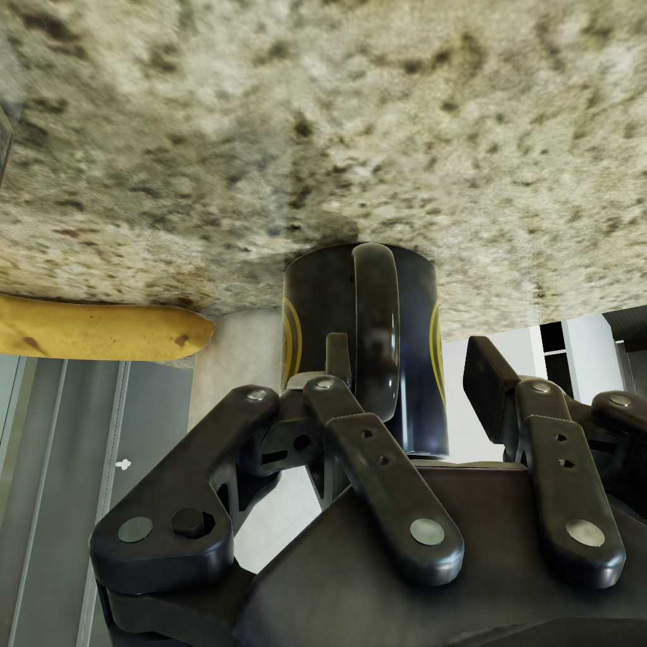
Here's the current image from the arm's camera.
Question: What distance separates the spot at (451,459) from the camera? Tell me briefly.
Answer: 154.6 centimeters.

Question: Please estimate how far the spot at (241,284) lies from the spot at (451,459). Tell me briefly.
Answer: About 143.9 centimeters apart.

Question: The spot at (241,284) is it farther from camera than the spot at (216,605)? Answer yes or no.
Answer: yes

